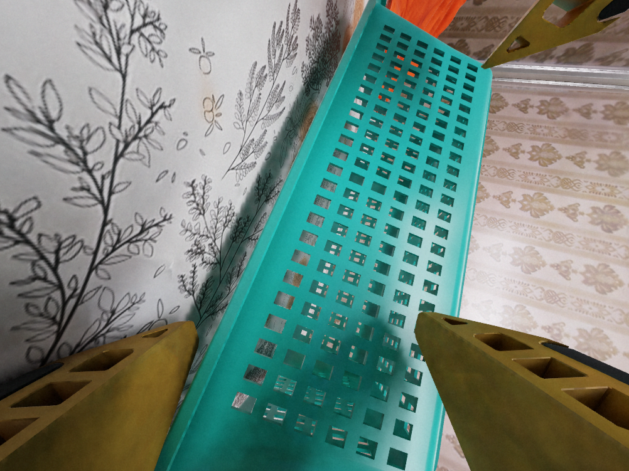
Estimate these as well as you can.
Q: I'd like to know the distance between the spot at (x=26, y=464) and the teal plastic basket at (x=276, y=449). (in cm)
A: 7.3 centimeters
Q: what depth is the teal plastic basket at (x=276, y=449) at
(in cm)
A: 8.3 centimeters
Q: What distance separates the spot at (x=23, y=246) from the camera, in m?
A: 0.049 meters
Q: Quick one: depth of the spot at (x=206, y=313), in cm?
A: 11.9 centimeters
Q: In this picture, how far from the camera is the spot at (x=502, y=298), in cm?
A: 49.2 centimeters
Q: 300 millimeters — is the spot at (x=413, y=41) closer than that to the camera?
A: Yes
